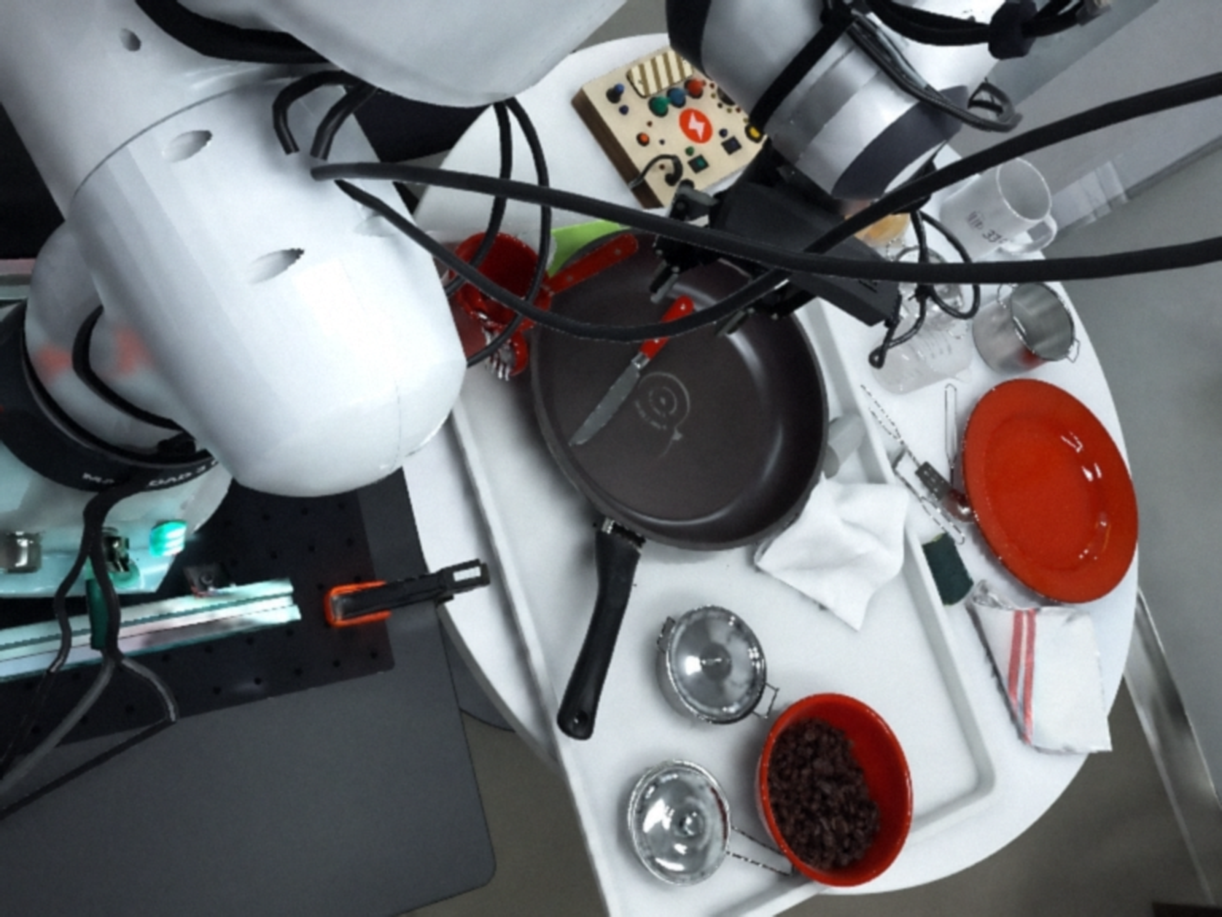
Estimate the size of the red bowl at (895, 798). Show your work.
Actual span ~ 16.2 cm
Edge pixels: (792, 705), (878, 876)
Span in pixels = sqrt((878 - 792)**2 + (876 - 705)**2) = 191 px
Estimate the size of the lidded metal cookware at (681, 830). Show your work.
Actual span ~ 9.5 cm
Edge pixels: (681, 766), (681, 886)
Span in pixels = 886 - 766 = 120 px
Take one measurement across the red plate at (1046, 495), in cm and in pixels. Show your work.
Actual span ~ 25.7 cm
Edge pixels: (996, 385), (1102, 596)
Span in pixels = sqrt((1102 - 996)**2 + (596 - 385)**2) = 236 px
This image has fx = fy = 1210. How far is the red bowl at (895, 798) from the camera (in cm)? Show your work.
Depth = focal length * actual span / span in pixels = 1210 * 16.2 / 191 = 102.6 cm
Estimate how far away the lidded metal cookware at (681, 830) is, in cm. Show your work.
Depth = focal length * actual span / span in pixels = 1210 * 9.5 / 120 = 95.8 cm
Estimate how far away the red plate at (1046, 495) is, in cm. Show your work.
Depth = focal length * actual span / span in pixels = 1210 * 25.7 / 236 = 131.8 cm
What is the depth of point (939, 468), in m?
1.300
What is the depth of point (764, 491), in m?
1.160
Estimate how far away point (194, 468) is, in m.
0.616
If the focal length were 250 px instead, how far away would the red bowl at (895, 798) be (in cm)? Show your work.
Depth = focal length * actual span / span in pixels = 250 * 16.2 / 191 = 21.2 cm
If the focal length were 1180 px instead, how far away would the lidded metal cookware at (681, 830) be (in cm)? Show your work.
Depth = focal length * actual span / span in pixels = 1180 * 9.5 / 120 = 93.4 cm
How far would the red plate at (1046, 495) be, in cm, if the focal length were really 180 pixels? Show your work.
Depth = focal length * actual span / span in pixels = 180 * 25.7 / 236 = 19.6 cm
